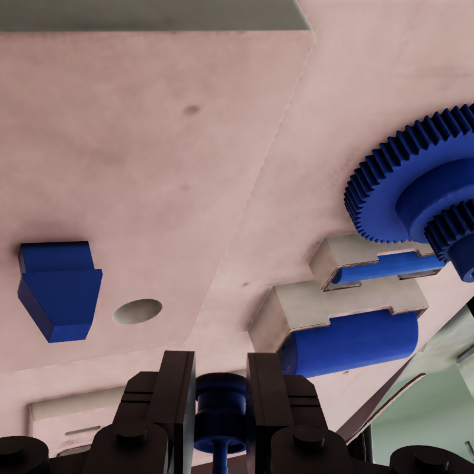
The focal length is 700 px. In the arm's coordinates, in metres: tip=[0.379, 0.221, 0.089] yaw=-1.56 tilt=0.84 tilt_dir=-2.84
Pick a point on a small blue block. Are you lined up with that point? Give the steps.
Small blue block: pixel (64, 317)
Going straight down, the gripper lands at: (153, 186)
Gap right in the image ≈ -0.030 m
Gap up in the image ≈ -0.012 m
Image right, in the arm's axes = (cos(yaw), sin(yaw)) = (cos(-1.56), sin(-1.56)) = (0.011, -1.000)
Image up, in the arm's axes = (-sin(yaw), cos(yaw)) = (1.000, 0.011)
Move = gap right × image right + gap up × image up = -0.030 × (0.011, -1.000) + (-0.012) × (1.000, 0.011) = (-0.012, 0.030) m
Goal = tip + move = (0.379, 0.221) + (-0.012, 0.030) = (0.367, 0.251) m
Distance to move = √((-0.012)² + 0.030²) = 0.032 m
Lined up (within 0.02 m)? 0.032 ≥ 0.02, so no
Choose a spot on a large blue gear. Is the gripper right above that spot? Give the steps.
Large blue gear: pixel (468, 167)
Going straight down, the gripper lands at: (153, 186)
Gap right in the image ≈ 0.101 m
Gap up in the image ≈ -0.029 m, ignoring height (the point only appears above the landing spot because of the viewpoint)
Image right, in the arm's axes = (cos(yaw), sin(yaw)) = (cos(-1.56), sin(-1.56)) = (0.011, -1.000)
Image up, in the arm's axes = (-sin(yaw), cos(yaw)) = (1.000, 0.011)
Move = gap right × image right + gap up × image up = 0.101 × (0.011, -1.000) + (-0.029) × (1.000, 0.011) = (-0.028, -0.101) m
Goal = tip + move = (0.379, 0.221) + (-0.028, -0.101) = (0.351, 0.120) m
Distance to move = √((-0.028)² + (-0.101)²) = 0.105 m
Lined up (within 0.02 m)? 0.105 ≥ 0.02, so no
